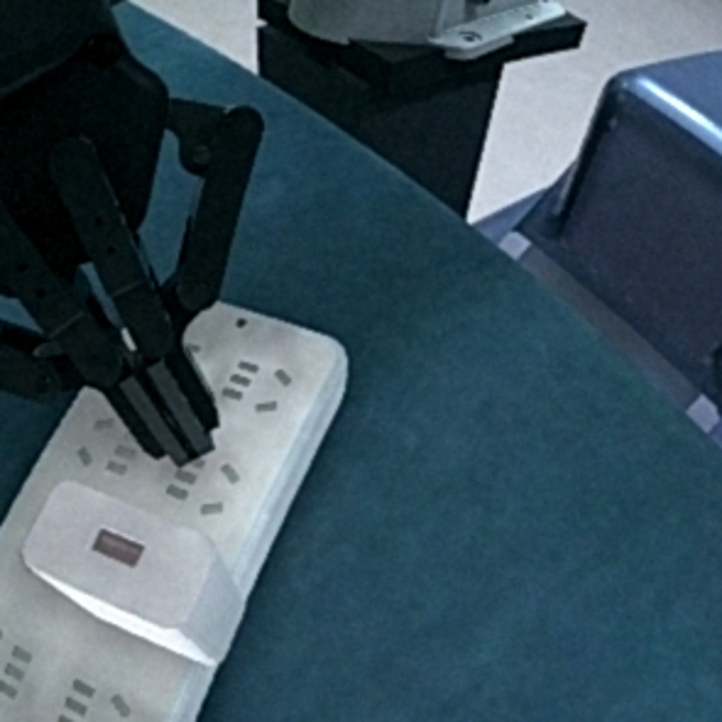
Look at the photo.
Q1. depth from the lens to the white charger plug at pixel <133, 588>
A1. ~5.5 inches.

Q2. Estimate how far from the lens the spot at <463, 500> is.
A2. ~9.6 inches.

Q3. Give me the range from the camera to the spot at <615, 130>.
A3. ~17.2 inches.

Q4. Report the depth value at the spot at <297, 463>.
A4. ~8.7 inches.

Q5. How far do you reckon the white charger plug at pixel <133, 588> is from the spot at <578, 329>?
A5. ~9.2 inches.

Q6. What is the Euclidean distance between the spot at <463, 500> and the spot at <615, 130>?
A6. ~13.2 inches.

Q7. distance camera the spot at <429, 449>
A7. ~10.1 inches.

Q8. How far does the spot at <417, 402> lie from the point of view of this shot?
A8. ~10.6 inches.

